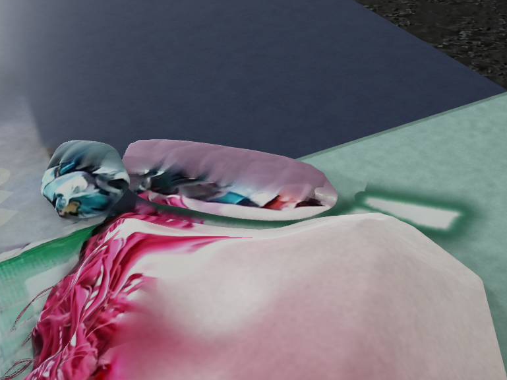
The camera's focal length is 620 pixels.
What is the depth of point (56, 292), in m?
0.424
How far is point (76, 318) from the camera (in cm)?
37.8
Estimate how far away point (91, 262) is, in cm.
39.4
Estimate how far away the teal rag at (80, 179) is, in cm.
50.9
